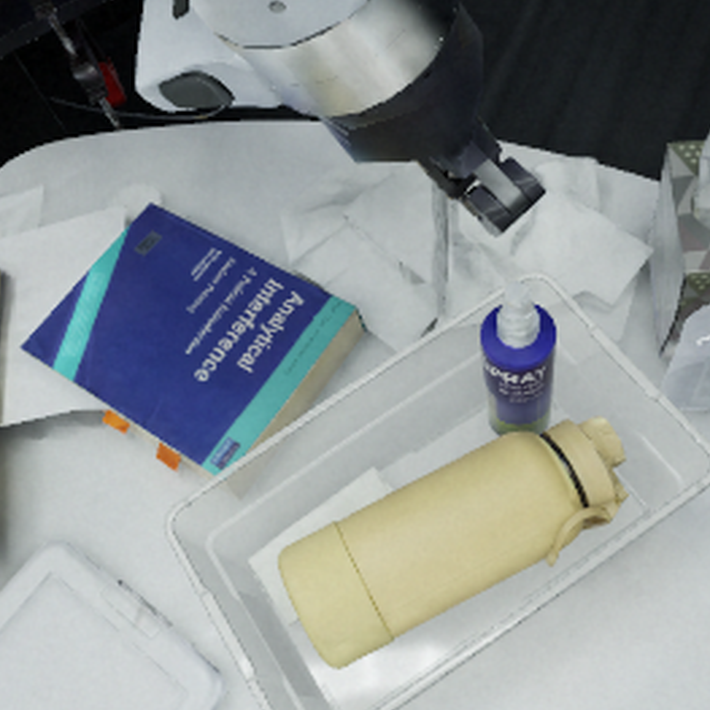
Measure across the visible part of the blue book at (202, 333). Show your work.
Physical span ≈ 19.2 cm
Edge pixels: (119, 430), (265, 262)
Span in pixels = √((265 - 119)² + (430 - 262)²) = 223 px
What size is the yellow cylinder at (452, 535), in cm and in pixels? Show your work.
Physical span ≈ 21.1 cm
Edge pixels: (297, 615), (574, 473)
Span in pixels = √((574 - 297)² + (615 - 473)²) = 311 px
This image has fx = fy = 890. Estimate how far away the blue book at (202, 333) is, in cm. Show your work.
Distance = focal length × physical span / span in pixels = 890 × 19.2 / 223 = 76.6 cm
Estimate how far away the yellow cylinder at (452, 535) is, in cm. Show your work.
Distance = focal length × physical span / span in pixels = 890 × 21.1 / 311 = 60.4 cm
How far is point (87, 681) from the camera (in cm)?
68.3
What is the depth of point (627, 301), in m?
0.753
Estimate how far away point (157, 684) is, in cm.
67.3
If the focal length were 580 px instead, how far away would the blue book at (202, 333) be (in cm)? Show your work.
Distance = focal length × physical span / span in pixels = 580 × 19.2 / 223 = 49.9 cm
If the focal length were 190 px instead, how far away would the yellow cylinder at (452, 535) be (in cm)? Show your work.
Distance = focal length × physical span / span in pixels = 190 × 21.1 / 311 = 12.9 cm
